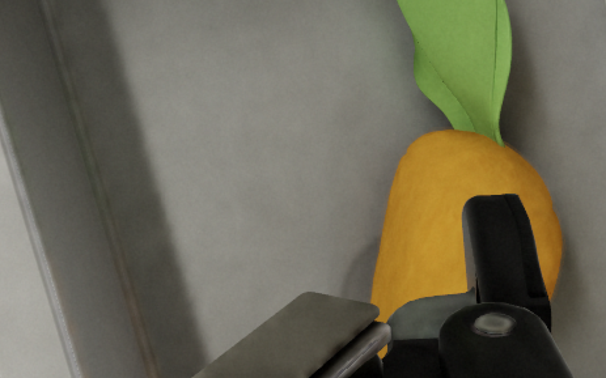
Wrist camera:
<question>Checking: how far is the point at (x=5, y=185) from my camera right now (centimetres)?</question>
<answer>22.9cm</answer>
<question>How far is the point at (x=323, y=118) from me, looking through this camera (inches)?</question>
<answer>12.0in</answer>
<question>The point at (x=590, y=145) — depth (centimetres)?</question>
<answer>31.1cm</answer>
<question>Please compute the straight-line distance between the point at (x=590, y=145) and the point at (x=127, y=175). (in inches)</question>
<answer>4.7in</answer>
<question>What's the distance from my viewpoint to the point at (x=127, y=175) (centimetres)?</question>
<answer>30.0cm</answer>
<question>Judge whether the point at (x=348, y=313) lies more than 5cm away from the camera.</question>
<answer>yes</answer>
